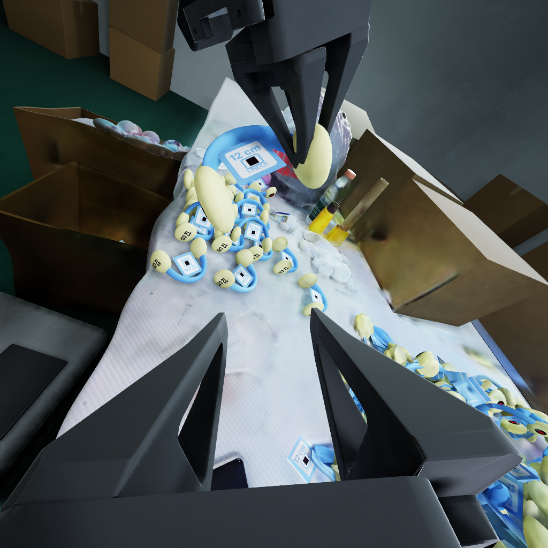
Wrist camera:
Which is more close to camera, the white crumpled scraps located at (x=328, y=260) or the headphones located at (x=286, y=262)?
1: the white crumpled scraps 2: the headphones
2
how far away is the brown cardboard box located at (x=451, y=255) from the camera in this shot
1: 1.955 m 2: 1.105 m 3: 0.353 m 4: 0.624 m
4
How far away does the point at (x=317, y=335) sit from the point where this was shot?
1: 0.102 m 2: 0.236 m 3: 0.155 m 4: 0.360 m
1
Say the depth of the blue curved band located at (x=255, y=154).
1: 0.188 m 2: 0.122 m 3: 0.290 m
1
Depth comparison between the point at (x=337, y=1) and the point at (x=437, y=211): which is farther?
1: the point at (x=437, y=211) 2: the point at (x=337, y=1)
1
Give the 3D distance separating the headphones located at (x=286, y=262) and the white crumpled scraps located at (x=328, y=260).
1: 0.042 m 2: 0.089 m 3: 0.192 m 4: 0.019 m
3
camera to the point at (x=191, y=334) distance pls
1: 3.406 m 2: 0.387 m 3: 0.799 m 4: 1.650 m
2
